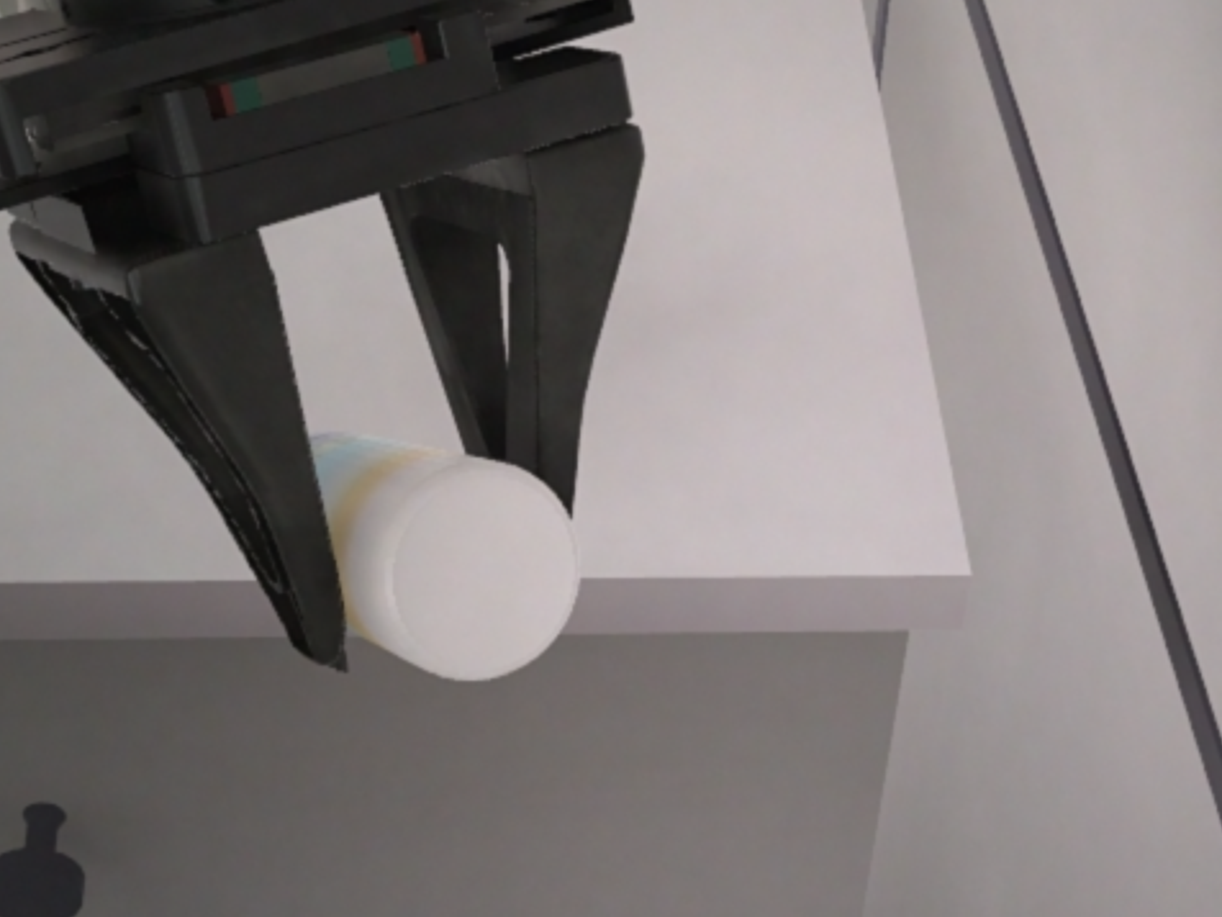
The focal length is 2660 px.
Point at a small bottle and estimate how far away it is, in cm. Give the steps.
Pixel: (455, 584)
Edges: (413, 662), (455, 452)
Span in pixels = √((455 - 413)² + (662 - 452)²) = 214 px
Actual span ≈ 3.2 cm
Depth = focal length · actual span / span in pixels = 2660 · 3.2 / 214 = 39.8 cm
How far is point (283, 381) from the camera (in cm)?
37.2
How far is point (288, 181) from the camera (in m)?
0.357
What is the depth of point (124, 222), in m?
0.380
